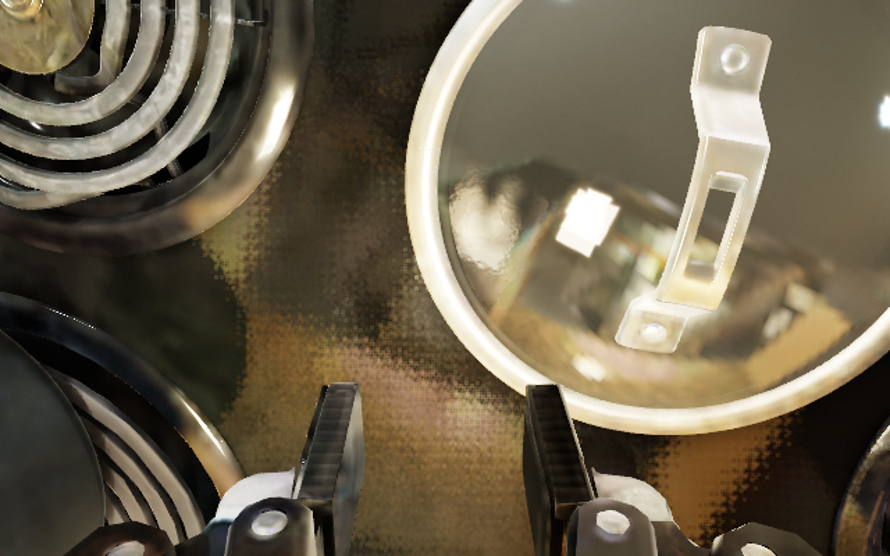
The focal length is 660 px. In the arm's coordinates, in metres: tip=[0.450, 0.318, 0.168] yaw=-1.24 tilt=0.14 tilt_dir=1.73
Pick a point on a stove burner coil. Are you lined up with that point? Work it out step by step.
Stove burner coil: at (63, 31)
Where the gripper would land: (479, 275)
Gap right in the image ≈ -0.138 m
Gap up in the image ≈ 0.078 m
Image right, in the arm's axes = (cos(yaw), sin(yaw)) = (cos(-1.24), sin(-1.24)) = (0.325, -0.946)
Image up, in the arm's axes = (-sin(yaw), cos(yaw)) = (0.946, 0.325)
Move = gap right * image right + gap up * image up = -0.138 * (0.325, -0.946) + 0.078 * (0.946, 0.325) = (0.029, 0.156) m
Goal = tip + move = (0.450, 0.318) + (0.029, 0.156) = (0.479, 0.474) m
Length of the move = sqrt(0.029^2 + 0.156^2) = 0.159 m
Lined up (within 0.02 m)? 0.159 >= 0.02, so no
